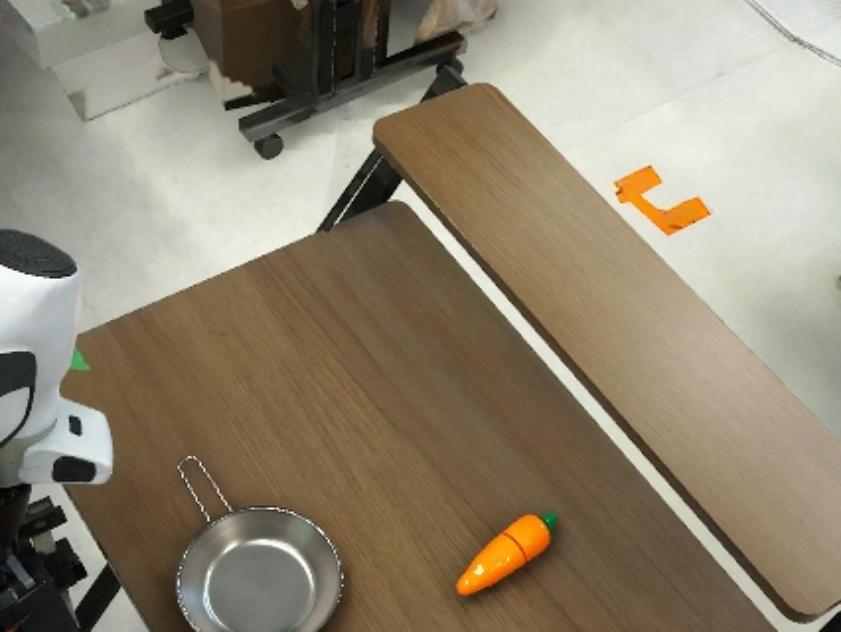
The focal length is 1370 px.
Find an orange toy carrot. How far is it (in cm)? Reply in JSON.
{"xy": [535, 540], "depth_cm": 118.8}
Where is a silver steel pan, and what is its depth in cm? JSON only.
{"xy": [247, 546], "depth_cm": 118.6}
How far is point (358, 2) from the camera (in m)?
2.303
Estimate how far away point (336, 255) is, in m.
1.403
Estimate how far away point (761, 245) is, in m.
2.443
